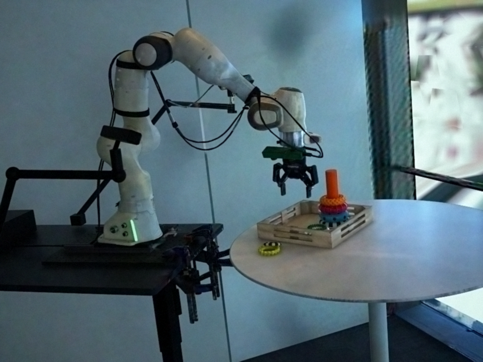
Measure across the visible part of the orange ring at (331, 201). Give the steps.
True size ~ 9.0 cm
Edges: (319, 200), (346, 199)
Size in pixels = sqrt((346 - 319)**2 + (200 - 199)**2) = 27 px
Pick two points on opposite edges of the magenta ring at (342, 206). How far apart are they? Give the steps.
True size ~ 9.6 cm
Edges: (318, 208), (347, 207)
Size in pixels = sqrt((347 - 318)**2 + (208 - 207)**2) = 29 px
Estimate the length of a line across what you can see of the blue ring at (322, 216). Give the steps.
True size ~ 9.3 cm
Edges: (320, 217), (347, 215)
Size in pixels = sqrt((347 - 320)**2 + (217 - 215)**2) = 27 px
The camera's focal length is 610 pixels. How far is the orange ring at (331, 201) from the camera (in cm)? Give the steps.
Depth = focal length * true size / size in pixels = 610 * 9.0 / 27 = 203.3 cm
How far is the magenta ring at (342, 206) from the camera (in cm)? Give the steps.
Depth = focal length * true size / size in pixels = 610 * 9.6 / 29 = 201.9 cm
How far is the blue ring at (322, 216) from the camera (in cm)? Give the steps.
Depth = focal length * true size / size in pixels = 610 * 9.3 / 27 = 210.1 cm
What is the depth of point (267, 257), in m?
1.859
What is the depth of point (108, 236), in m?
2.100
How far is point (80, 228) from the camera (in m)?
2.466
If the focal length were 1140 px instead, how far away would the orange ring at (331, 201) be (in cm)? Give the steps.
Depth = focal length * true size / size in pixels = 1140 * 9.0 / 27 = 380.0 cm
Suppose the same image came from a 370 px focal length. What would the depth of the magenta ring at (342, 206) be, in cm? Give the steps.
Depth = focal length * true size / size in pixels = 370 * 9.6 / 29 = 122.5 cm
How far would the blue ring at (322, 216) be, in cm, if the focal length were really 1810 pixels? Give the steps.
Depth = focal length * true size / size in pixels = 1810 * 9.3 / 27 = 623.4 cm
